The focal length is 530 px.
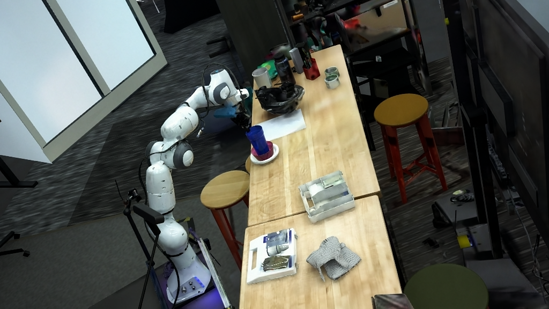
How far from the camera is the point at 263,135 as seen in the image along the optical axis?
2609 millimetres

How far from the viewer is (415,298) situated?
2122mm

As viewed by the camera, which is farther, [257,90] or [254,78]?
[254,78]

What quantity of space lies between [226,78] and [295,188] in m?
0.603

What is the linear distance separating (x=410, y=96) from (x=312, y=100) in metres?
0.691

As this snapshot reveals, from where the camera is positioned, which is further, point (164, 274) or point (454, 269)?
point (164, 274)

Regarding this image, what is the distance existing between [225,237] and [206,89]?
3.661ft

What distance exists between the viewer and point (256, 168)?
2.653m

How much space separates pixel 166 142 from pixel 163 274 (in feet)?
2.536

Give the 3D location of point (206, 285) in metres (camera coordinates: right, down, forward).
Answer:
(-0.310, 0.594, 2.387)

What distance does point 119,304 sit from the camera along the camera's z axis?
2.553 meters

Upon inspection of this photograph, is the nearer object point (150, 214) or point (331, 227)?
point (150, 214)

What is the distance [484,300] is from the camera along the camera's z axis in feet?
6.602

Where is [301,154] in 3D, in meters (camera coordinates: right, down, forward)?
(0.134, 0.001, 2.612)

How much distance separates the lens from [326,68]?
3129mm

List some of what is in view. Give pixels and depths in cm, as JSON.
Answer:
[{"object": "light grey box", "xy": [340, 198], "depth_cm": 218.5}, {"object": "plastic packet", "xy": [288, 261], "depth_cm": 202.5}, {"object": "wooden stool", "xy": [237, 185], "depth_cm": 314.8}, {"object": "grey cloth", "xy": [333, 252], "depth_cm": 193.7}, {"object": "black bike helmet", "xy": [293, 97], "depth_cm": 286.0}]

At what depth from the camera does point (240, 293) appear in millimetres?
2025

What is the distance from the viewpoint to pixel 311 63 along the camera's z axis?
10.337 feet
